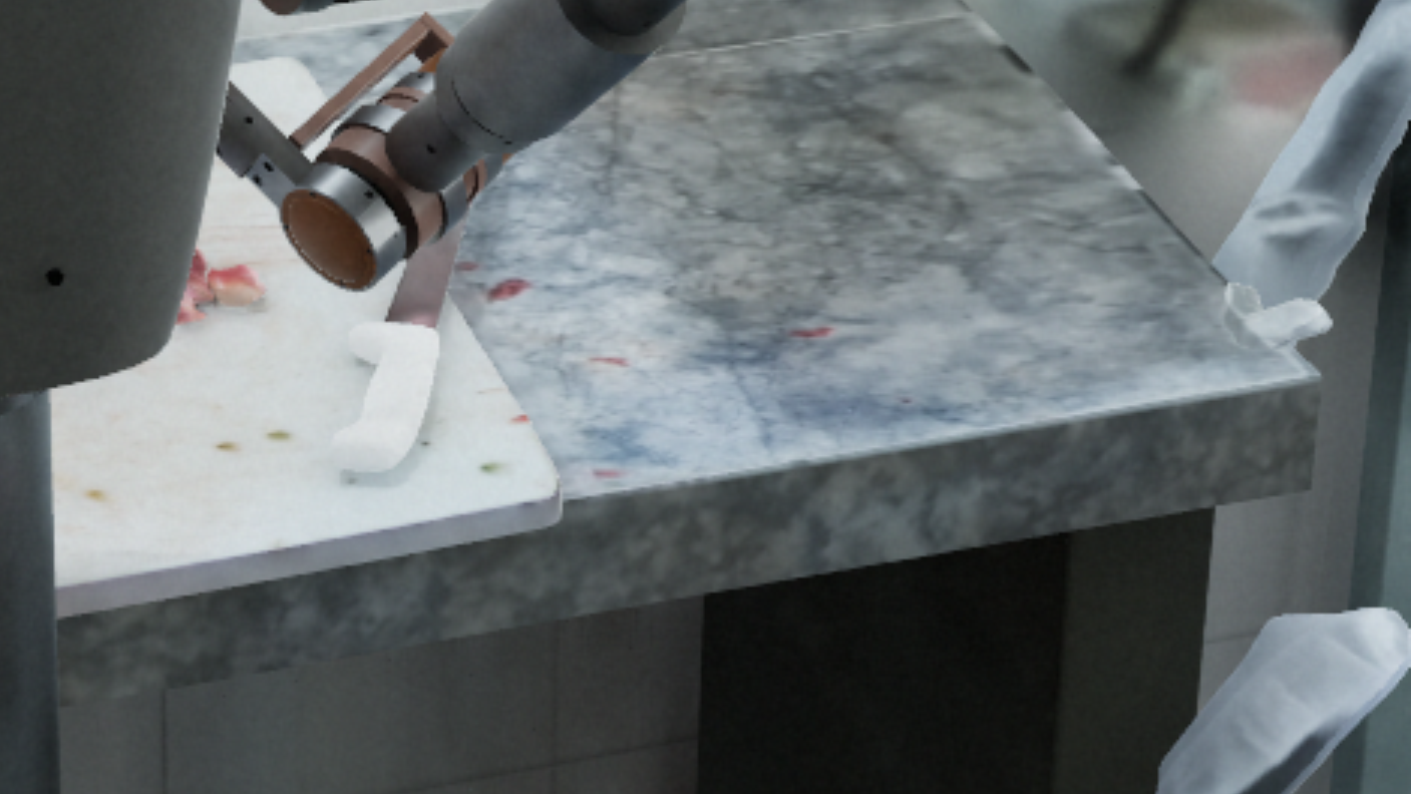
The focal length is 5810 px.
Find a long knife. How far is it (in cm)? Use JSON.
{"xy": [395, 389], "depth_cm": 294.9}
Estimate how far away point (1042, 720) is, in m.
3.233
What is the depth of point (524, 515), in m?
2.896
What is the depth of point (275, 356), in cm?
302.9
